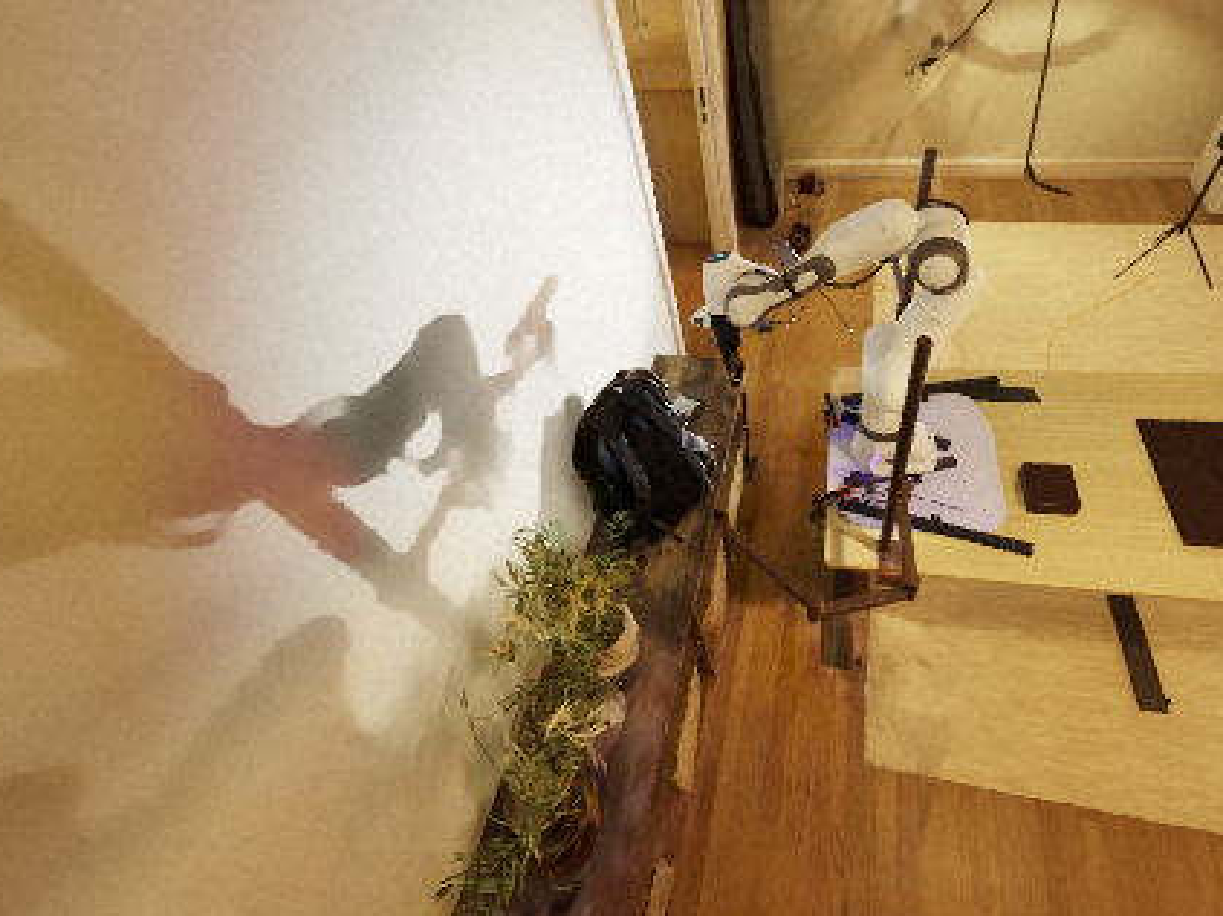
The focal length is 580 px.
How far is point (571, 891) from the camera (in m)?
1.209
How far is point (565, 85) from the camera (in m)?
1.445
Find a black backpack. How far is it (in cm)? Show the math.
Pixel: (660, 489)
Edges: (591, 499), (688, 431)
Apparent span = sqrt((688 - 591)**2 + (499 - 431)**2) = 118 px
Actual span ~ 33.1 cm
Depth = focal length * actual span / apparent span = 580 * 33.1 / 118 = 162.7 cm
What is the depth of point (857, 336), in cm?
319.6
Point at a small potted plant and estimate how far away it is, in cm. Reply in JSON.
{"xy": [516, 801], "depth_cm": 124.6}
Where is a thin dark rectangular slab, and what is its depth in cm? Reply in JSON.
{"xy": [1204, 458], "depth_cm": 149.1}
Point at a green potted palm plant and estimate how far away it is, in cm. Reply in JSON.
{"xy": [597, 593], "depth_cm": 119.3}
